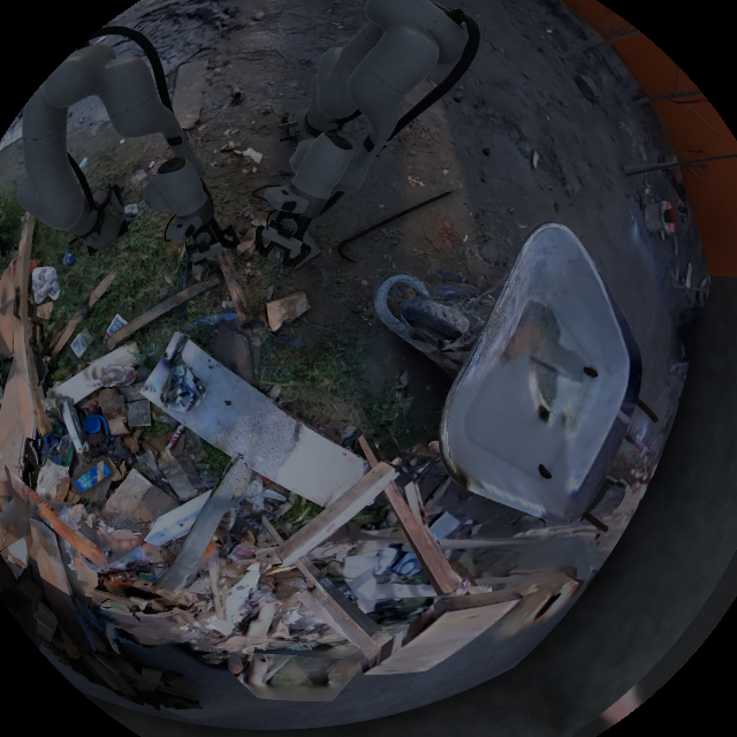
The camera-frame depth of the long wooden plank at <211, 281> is 32 inches.
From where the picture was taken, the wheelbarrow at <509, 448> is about 32 inches away.
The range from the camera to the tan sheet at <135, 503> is 27 inches.
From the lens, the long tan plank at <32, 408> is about 20 inches away.
